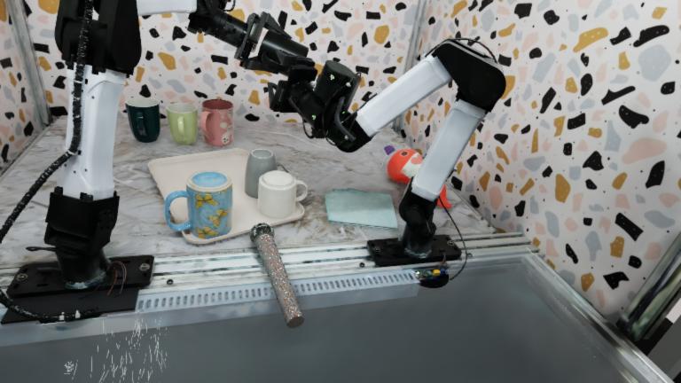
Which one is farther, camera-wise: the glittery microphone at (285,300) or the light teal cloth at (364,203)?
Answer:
The light teal cloth lies farther out.
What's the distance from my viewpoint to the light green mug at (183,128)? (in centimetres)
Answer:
105.3 centimeters from the camera.
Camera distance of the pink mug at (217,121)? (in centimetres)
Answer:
I'd say 110.1 centimeters.
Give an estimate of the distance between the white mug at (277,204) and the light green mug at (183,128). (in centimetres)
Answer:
Roughly 41.4 centimeters.
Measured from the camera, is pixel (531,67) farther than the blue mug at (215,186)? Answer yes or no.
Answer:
yes
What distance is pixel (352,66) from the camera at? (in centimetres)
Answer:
It's 140.2 centimeters away.
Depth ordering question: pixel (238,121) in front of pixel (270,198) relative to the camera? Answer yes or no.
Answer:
no
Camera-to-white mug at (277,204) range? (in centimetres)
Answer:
Its depth is about 84.2 centimeters.
